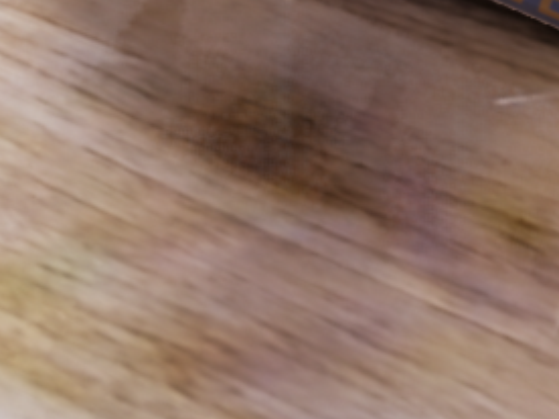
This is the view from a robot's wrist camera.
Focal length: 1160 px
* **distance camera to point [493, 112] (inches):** 9
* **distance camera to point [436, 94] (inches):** 9
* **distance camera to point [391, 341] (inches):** 8
